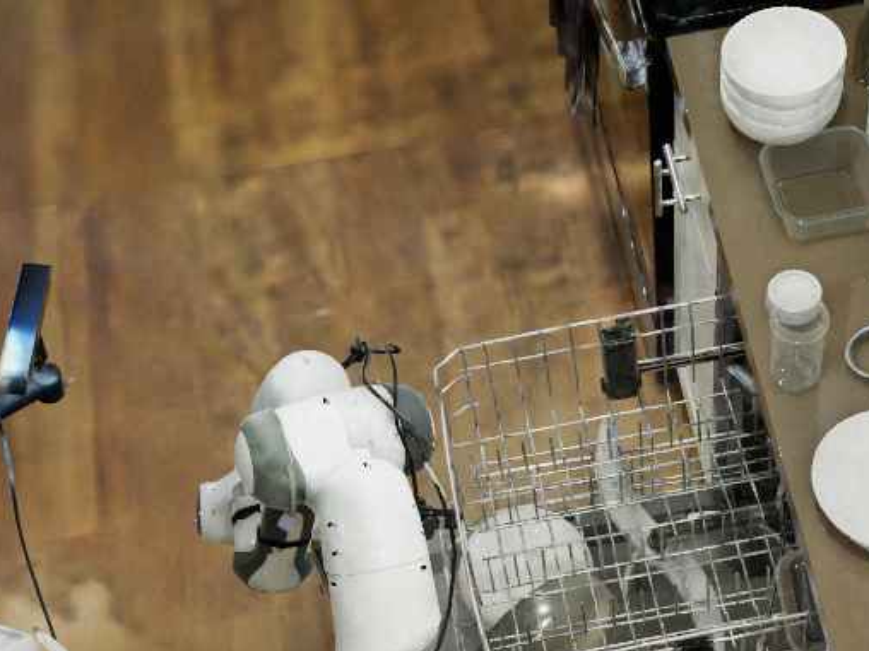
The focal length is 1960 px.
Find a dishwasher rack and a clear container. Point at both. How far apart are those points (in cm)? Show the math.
Dishwasher rack: pixel (620, 498), depth: about 280.1 cm
Clear container: pixel (799, 176), depth: about 263.6 cm
Difference in the image plane: about 49.5 cm
Depth difference = 280.1 - 263.6 = 16.5 cm
Distance = sqrt(difference in the image plane^2 + depth difference^2) = sqrt(49.5^2 + 16.5^2) = 52.2 cm
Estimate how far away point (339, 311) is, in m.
3.76
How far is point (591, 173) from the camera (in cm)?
388.0
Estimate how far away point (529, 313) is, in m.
3.71
